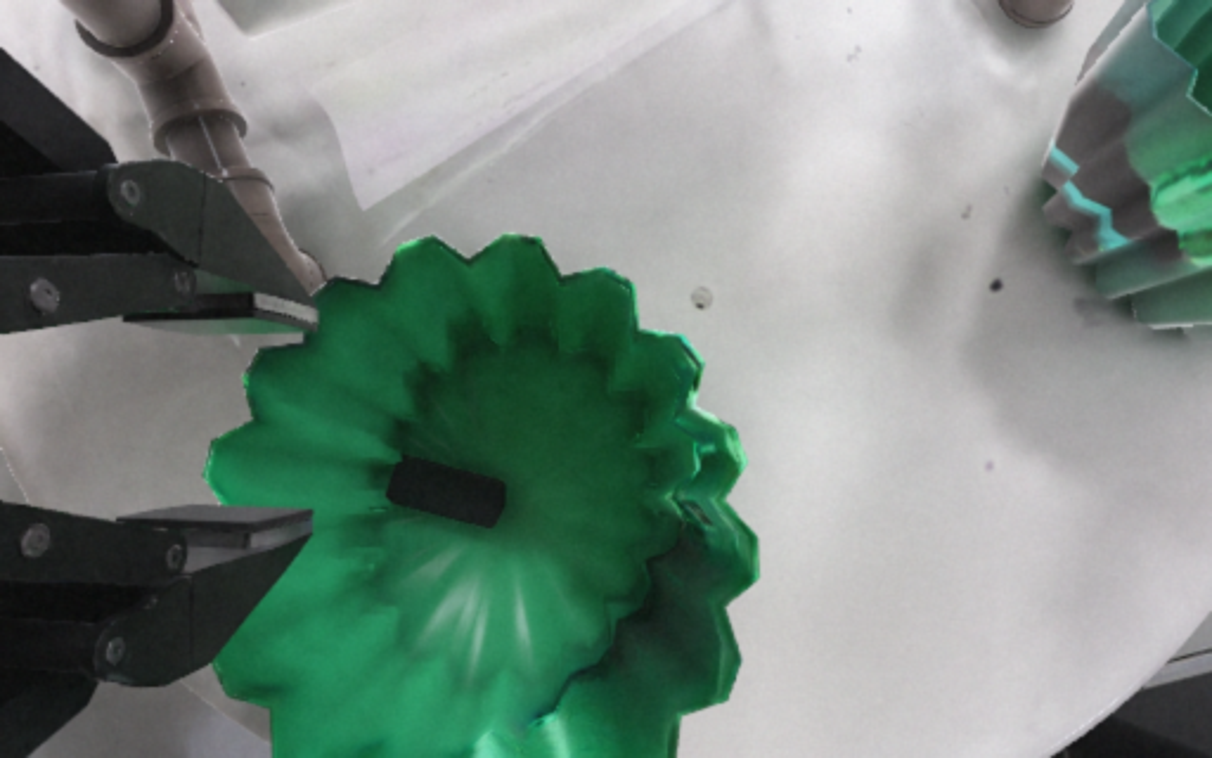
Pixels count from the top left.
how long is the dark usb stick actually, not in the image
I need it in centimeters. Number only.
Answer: 4.5
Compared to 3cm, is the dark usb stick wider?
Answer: No.
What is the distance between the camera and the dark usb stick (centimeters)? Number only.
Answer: 30.5
